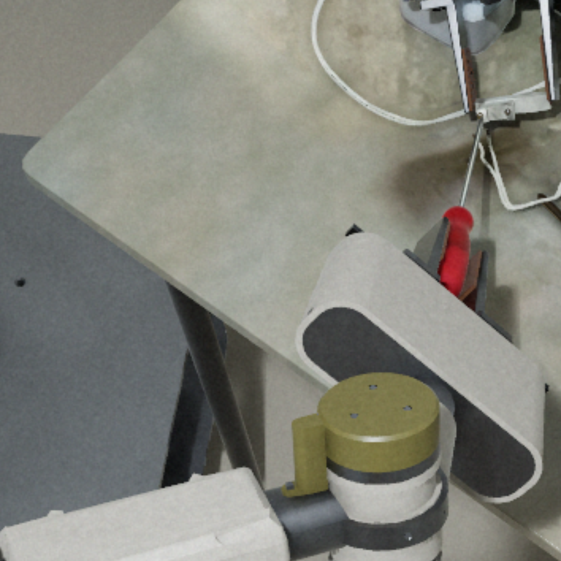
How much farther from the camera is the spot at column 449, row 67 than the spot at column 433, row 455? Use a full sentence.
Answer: Behind the spot at column 433, row 455, at a greater camera distance, sits the spot at column 449, row 67, by 22.7in.
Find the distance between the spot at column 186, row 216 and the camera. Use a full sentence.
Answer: The spot at column 186, row 216 appears at a camera distance of 44.2in.
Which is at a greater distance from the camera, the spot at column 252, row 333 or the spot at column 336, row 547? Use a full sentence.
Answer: In terms of distance to the camera, between the spot at column 252, row 333 and the spot at column 336, row 547 the larger belongs to the spot at column 252, row 333.
